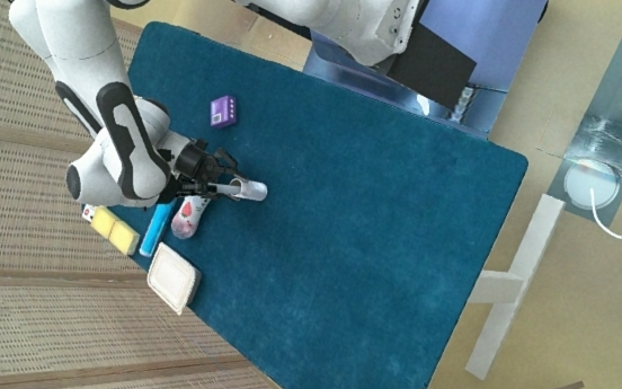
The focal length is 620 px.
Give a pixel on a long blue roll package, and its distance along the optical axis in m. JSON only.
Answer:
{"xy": [153, 233], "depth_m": 1.814}

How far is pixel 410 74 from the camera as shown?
1.47 metres

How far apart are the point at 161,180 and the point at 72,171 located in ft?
0.59

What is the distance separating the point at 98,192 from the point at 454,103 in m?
0.94

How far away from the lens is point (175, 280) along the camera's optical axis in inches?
67.63

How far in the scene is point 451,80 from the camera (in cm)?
159.4

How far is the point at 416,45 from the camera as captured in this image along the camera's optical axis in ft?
4.71

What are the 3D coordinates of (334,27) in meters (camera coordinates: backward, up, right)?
(-1.274, 0.343, 0.048)

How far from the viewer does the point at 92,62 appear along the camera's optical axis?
3.352 feet

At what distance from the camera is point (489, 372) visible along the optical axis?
191.3 cm

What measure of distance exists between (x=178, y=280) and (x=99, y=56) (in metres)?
0.82

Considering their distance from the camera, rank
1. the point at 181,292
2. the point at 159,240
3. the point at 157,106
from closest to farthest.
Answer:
1. the point at 157,106
2. the point at 181,292
3. the point at 159,240

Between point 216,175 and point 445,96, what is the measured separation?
2.045 feet

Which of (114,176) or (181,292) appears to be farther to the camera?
(181,292)

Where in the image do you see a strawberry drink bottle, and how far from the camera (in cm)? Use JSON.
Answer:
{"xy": [189, 222], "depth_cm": 170.5}

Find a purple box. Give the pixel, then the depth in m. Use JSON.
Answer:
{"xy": [218, 109], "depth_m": 1.721}

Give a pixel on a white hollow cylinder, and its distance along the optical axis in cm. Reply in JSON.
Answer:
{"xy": [256, 192], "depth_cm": 156.9}

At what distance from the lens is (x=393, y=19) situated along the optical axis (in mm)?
1355

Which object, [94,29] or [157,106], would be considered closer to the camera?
[94,29]

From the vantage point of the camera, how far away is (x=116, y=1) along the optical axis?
926 millimetres

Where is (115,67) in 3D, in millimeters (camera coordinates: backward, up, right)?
(-1050, 214, -328)

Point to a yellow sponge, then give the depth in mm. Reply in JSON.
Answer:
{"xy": [108, 220], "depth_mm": 1990}
